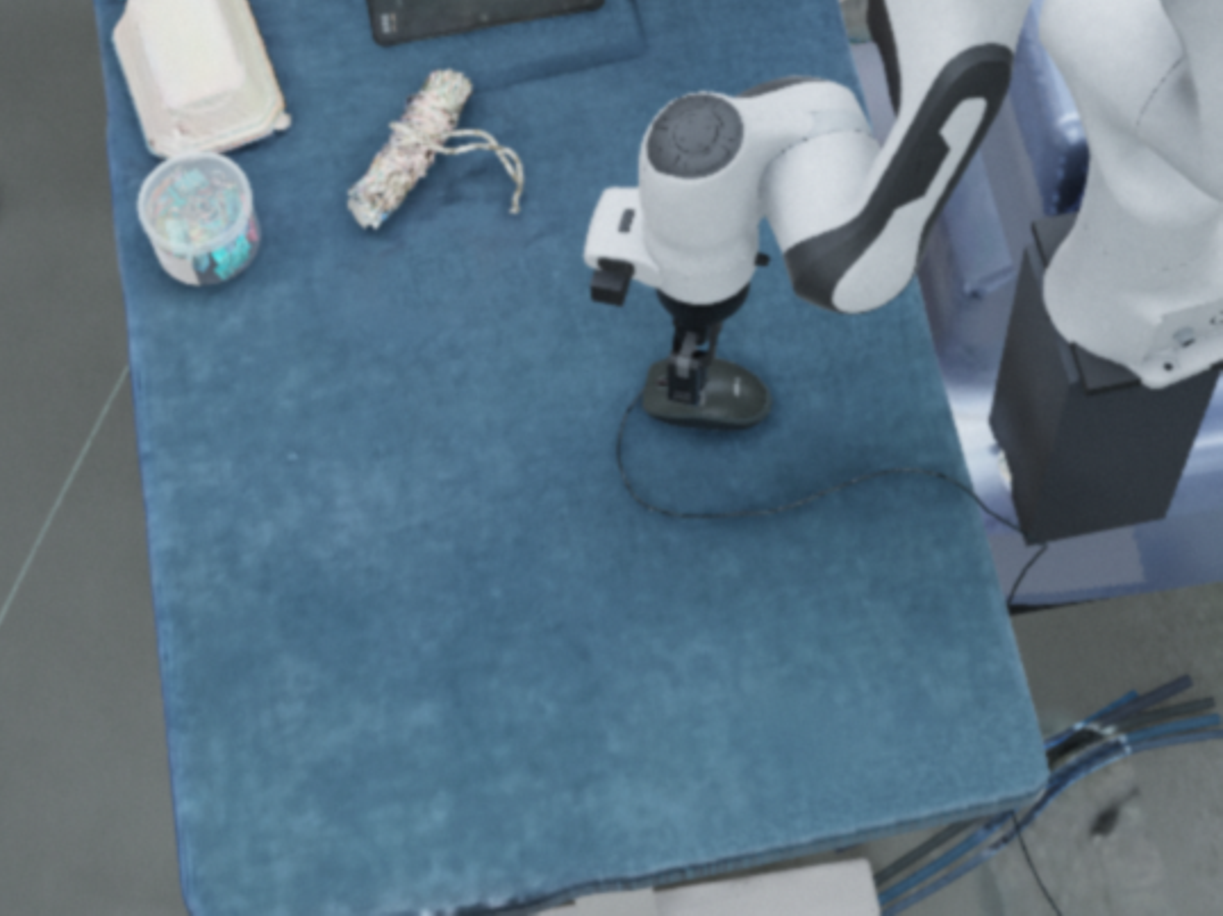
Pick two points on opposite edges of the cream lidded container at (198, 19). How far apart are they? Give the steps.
Real size ≈ 13.0 cm
Edge pixels: (129, 84), (261, 40)
Size in pixels = sqrt((261 - 129)^2 + (84 - 40)^2) = 139 px
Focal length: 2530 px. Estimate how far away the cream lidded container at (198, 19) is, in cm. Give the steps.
Depth = focal length * real size / size in pixels = 2530 * 13.0 / 139 = 236.6 cm
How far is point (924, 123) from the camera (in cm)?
171.1
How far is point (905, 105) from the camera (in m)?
1.72
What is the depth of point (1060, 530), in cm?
247.6
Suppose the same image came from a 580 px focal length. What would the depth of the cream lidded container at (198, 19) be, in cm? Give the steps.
Depth = focal length * real size / size in pixels = 580 * 13.0 / 139 = 54.2 cm
